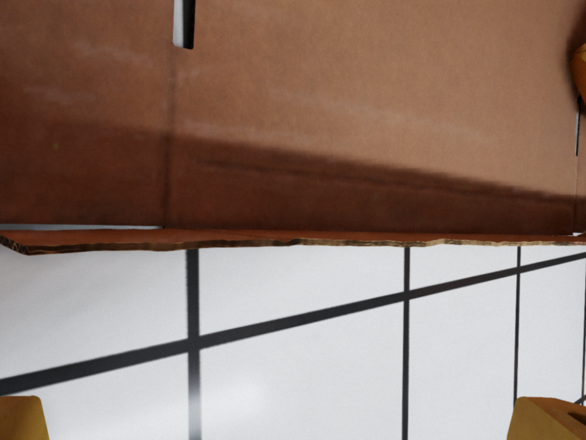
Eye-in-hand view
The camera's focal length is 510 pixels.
(1) Between the point at 269,363 and the point at 340,1, how far is it?
A. 2.4 inches
B. 4.9 inches
C. 20.0 inches
D. 9.9 inches
Solution: B.
(2) Between the point at 219,304 and the point at 168,114, how far is it?
A. 4.3 inches
B. 2.2 inches
Solution: B.
(3) Between the point at 531,403 and the point at 39,241, how far is it?
A. 5.3 inches
B. 3.4 inches
Solution: B.
(4) In this picture, how far from the camera is the point at 39,241?
A. 1.9 inches
B. 1.1 inches
C. 3.1 inches
Solution: C.
